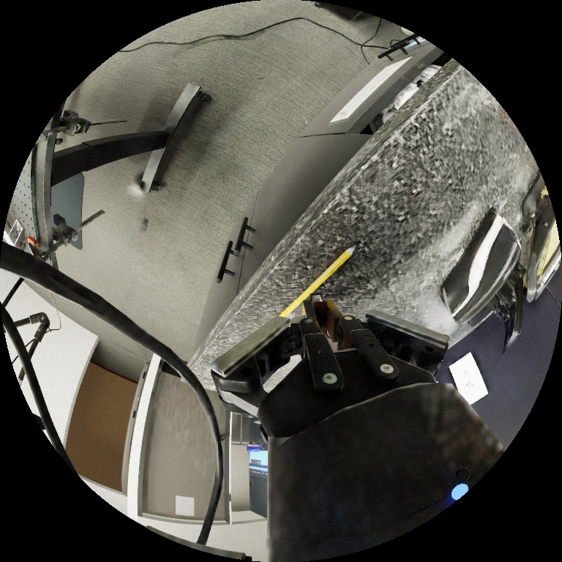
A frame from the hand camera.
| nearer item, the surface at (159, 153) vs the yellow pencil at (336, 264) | the yellow pencil at (336, 264) |
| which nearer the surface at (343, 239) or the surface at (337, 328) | the surface at (337, 328) |
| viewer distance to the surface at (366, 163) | 12.8 centimeters |
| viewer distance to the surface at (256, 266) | 29.6 centimeters |
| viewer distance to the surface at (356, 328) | 11.0 centimeters |
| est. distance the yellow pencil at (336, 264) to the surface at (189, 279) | 133.4 centimeters |
